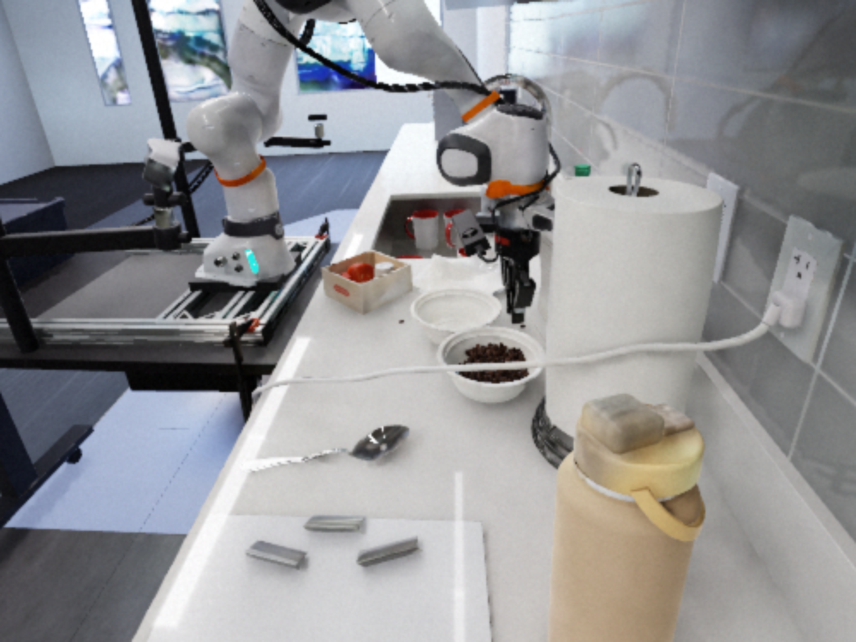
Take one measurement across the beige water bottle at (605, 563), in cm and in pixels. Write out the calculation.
Actual size ≈ 9.2 cm
Opposite edges: (551, 560), (688, 569)
Apparent size = √((688 - 551)² + (569 - 560)²) = 137 px
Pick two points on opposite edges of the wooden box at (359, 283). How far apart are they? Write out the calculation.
Actual size ≈ 17.9 cm
Opposite edges: (328, 296), (410, 264)
Apparent size = √((410 - 328)² + (296 - 264)²) = 88 px
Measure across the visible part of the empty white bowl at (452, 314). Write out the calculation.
Actual size ≈ 8.5 cm
Opposite edges: (448, 287), (464, 330)
Apparent size = √((464 - 448)² + (330 - 287)²) = 46 px
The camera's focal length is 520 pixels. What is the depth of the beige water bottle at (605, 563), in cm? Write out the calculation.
Distance = focal length × actual size / apparent size = 520 × 9.2 / 137 = 34.9 cm
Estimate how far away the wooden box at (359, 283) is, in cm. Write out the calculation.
Distance = focal length × actual size / apparent size = 520 × 17.9 / 88 = 105.8 cm
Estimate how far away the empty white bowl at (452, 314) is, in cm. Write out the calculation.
Distance = focal length × actual size / apparent size = 520 × 8.5 / 46 = 96.1 cm
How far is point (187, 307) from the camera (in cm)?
108.7
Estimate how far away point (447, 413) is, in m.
0.718
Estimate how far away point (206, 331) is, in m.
0.987
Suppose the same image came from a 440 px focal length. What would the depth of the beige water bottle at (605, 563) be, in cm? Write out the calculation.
Distance = focal length × actual size / apparent size = 440 × 9.2 / 137 = 29.5 cm
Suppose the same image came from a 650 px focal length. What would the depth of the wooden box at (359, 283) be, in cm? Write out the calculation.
Distance = focal length × actual size / apparent size = 650 × 17.9 / 88 = 132.2 cm
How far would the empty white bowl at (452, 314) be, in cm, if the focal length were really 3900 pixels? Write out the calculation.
Distance = focal length × actual size / apparent size = 3900 × 8.5 / 46 = 720.7 cm
